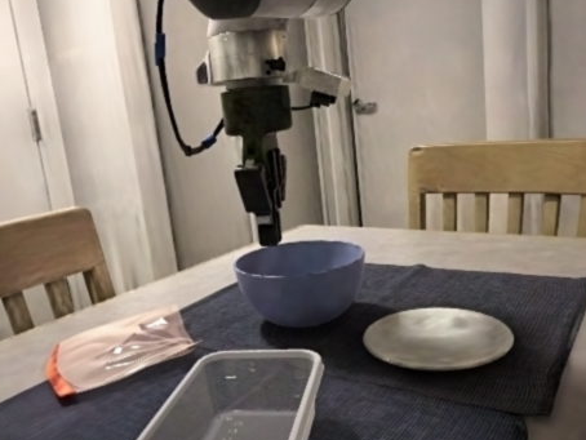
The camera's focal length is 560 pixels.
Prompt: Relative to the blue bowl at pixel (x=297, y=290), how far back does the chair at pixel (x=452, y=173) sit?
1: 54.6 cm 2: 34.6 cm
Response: 1

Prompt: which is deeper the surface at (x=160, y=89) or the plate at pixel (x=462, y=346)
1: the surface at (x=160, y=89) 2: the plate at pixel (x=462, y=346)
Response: 1

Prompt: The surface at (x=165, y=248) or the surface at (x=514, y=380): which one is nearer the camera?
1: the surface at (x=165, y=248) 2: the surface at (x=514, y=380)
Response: 2

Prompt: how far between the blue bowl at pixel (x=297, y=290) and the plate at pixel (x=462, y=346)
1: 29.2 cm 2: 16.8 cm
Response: 2

